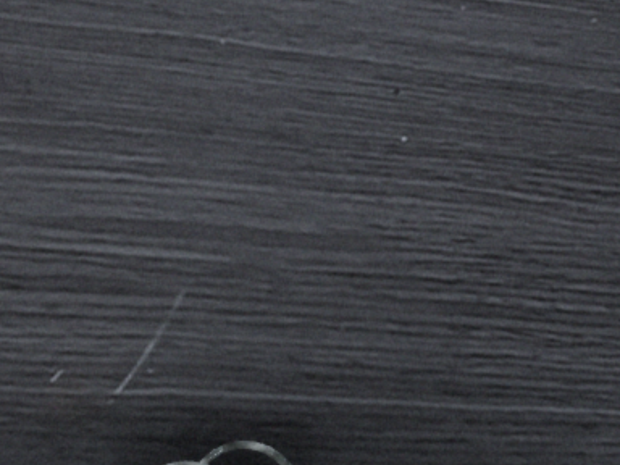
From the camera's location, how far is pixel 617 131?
0.261m

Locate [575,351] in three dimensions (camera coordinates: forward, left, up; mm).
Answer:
(220, -63, -28)

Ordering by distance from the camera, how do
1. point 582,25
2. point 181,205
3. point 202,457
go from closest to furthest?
point 202,457, point 181,205, point 582,25

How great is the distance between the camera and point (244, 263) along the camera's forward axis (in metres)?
0.205

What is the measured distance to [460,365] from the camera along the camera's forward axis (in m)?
0.209

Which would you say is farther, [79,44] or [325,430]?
[79,44]

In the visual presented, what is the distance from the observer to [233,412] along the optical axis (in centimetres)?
18.7

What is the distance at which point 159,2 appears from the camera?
0.777 ft

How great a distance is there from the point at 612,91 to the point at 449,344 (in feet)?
0.343

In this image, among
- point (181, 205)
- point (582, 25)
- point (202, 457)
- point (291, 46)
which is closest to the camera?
point (202, 457)

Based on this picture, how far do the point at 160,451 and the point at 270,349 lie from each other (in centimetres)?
3.3

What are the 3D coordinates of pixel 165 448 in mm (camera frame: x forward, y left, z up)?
(180, 29, -43)

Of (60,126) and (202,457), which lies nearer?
(202,457)

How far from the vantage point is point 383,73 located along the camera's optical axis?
0.247 m

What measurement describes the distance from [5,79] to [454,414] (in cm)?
13.1

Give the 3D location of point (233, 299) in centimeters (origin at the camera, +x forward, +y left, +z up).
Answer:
(20.0, 1.7, -1.5)

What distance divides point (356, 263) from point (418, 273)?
1.6 cm

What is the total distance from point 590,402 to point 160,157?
11.5 centimetres

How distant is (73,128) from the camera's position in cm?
21.0

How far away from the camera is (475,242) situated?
22.7 cm

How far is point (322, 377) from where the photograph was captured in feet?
0.647

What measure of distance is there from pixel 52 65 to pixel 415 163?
96 millimetres
